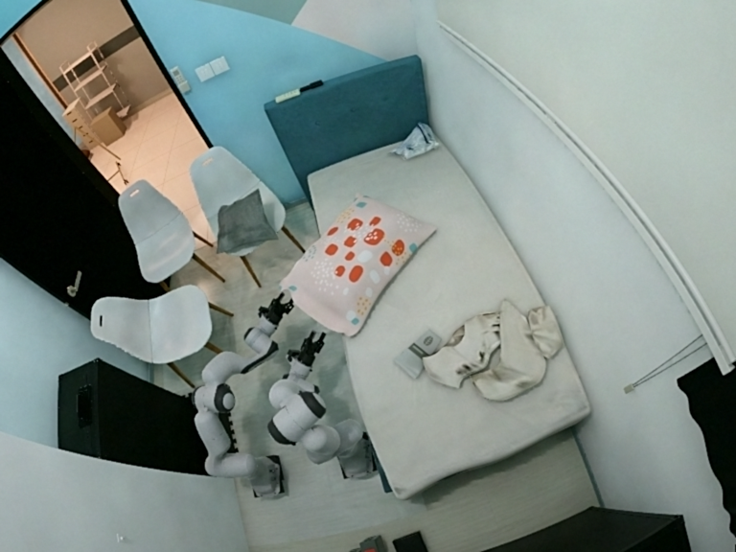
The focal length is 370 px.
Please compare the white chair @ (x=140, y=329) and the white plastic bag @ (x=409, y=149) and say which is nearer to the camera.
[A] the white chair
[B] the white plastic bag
A
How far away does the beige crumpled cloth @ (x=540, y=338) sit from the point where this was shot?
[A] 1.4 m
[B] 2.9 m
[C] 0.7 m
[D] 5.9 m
A
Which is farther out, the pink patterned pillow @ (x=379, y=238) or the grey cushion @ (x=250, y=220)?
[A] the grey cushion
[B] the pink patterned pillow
A
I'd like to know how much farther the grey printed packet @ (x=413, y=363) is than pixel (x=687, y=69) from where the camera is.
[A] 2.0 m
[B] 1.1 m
B
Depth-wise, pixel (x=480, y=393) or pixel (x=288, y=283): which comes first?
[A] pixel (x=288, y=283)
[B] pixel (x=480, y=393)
B
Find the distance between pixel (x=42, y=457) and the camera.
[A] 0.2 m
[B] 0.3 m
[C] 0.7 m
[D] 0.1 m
C
